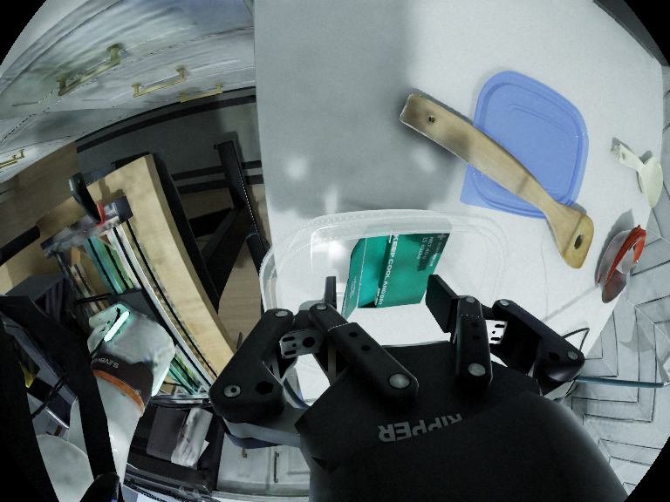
Between the wooden spatula at (447, 135) and the cream plastic rice spoon at (616, 152), the distance is 26.3 centimeters.
Between point (502, 18) and the power cable at (591, 378), the distance is 40.9 centimeters.
Between point (408, 287) and point (522, 276), the distance is 15.5 centimeters.
